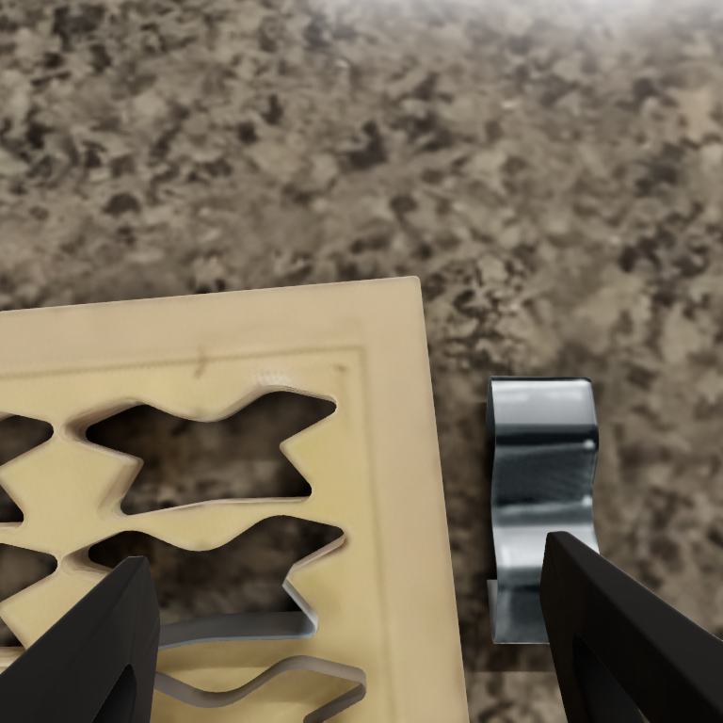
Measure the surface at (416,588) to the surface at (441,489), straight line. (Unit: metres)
0.022 m
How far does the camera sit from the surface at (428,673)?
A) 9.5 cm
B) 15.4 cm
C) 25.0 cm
B)
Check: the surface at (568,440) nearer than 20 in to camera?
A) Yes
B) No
A)
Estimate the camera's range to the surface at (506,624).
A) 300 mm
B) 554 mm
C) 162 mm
C)
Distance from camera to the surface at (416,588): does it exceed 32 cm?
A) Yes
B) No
B)
